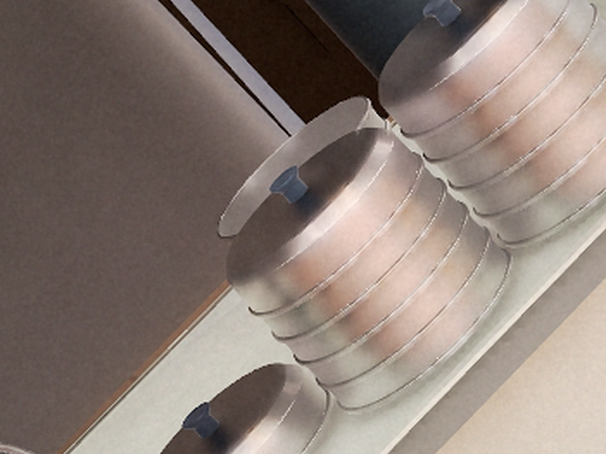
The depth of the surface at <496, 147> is 8.5 ft.
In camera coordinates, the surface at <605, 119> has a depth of 8.5 ft.
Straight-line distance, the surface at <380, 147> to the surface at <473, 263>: 0.3 ft.
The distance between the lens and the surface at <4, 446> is 9.1 ft.
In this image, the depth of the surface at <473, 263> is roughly 8.5 ft.
